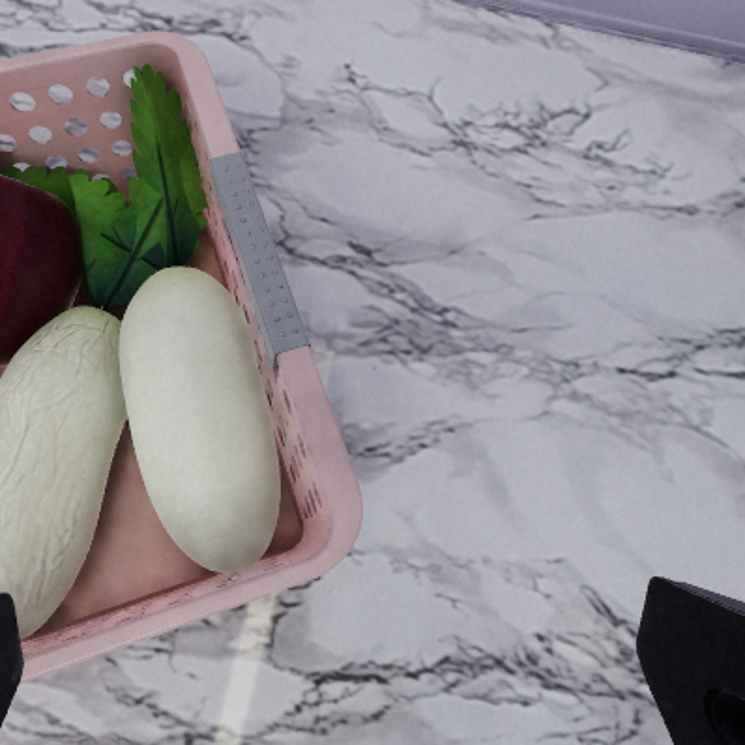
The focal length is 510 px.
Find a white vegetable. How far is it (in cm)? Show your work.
Pixel: (188, 394)
Edge pixels: (120, 333), (239, 306)
Size in pixels = √((239 - 120)² + (333 - 306)²) = 122 px
Actual size ≈ 4.9 cm
Distance from the camera = focal length × actual size / size in pixels = 510 × 4.9 / 122 = 20.5 cm
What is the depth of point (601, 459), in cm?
24.4
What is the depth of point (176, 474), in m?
0.183
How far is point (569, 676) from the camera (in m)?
0.217
